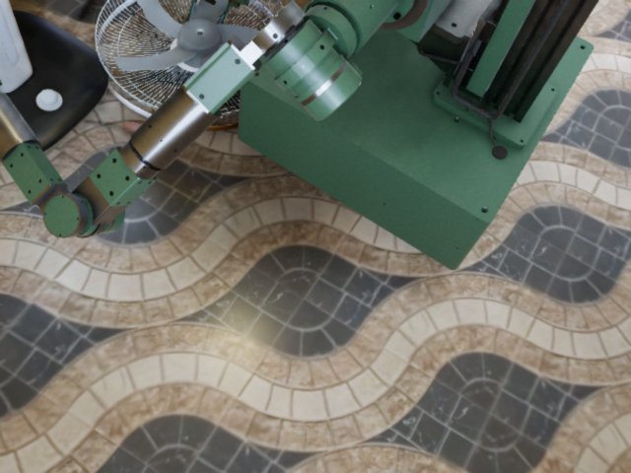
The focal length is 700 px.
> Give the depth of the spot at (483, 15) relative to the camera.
3.6 feet
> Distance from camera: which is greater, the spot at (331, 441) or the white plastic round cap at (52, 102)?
the white plastic round cap at (52, 102)
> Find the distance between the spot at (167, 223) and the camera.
4.5 feet
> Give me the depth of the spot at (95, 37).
4.9 feet
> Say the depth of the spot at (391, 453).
4.0 feet
